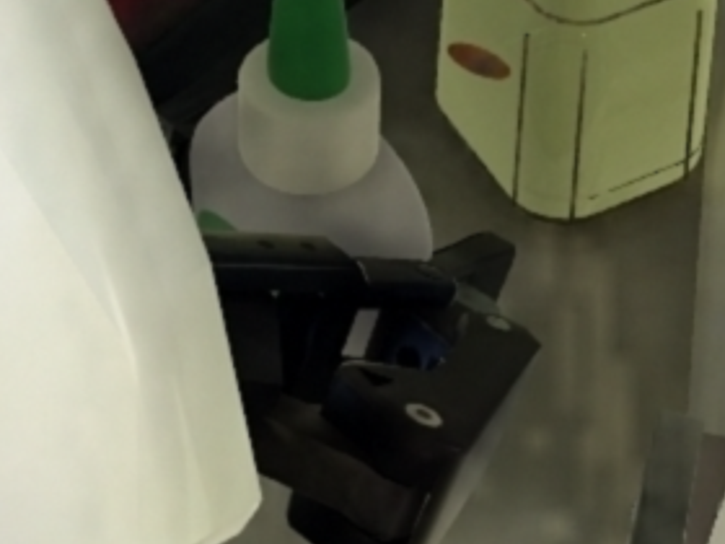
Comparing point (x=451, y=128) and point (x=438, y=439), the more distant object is point (x=451, y=128).
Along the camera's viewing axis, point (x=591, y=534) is 37.2 centimetres out.
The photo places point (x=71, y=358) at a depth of 12.8 centimetres.
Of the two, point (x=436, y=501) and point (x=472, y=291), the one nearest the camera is point (x=436, y=501).
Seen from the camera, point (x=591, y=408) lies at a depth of 39.5 centimetres.
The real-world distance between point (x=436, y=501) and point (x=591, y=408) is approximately 17.3 centimetres.
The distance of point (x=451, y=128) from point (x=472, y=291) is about 16.6 centimetres.
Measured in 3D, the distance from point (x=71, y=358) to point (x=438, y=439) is 10.5 centimetres.
